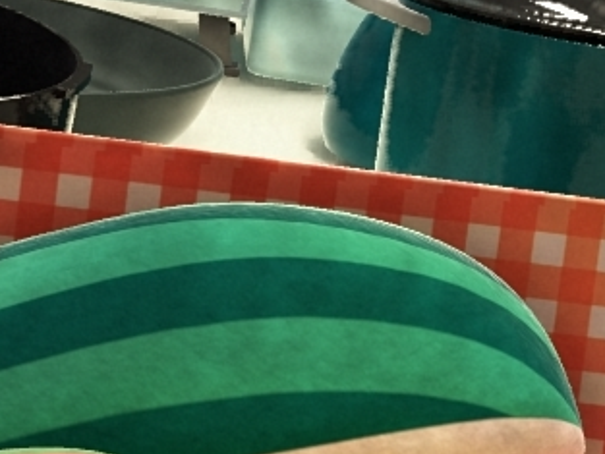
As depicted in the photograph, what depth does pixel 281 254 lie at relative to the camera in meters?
0.32

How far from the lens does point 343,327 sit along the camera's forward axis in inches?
12.54

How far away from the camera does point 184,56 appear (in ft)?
2.90

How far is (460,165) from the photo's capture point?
2.362 feet

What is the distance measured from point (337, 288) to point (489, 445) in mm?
32

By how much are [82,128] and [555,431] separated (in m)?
0.43

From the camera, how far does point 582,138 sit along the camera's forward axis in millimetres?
708

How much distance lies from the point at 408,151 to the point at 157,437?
0.43 meters

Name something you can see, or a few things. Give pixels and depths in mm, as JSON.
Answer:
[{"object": "dark pot lid", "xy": [584, 2], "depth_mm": 724}]

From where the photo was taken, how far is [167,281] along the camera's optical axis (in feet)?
1.04

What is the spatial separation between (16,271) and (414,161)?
418mm

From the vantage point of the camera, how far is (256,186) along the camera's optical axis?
1.182 ft

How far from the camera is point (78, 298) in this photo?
1.036 ft

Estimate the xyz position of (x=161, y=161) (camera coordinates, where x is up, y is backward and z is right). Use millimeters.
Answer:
(10, -358, -22)

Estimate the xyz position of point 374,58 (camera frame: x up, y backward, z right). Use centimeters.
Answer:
(6.4, -88.8, 2.7)
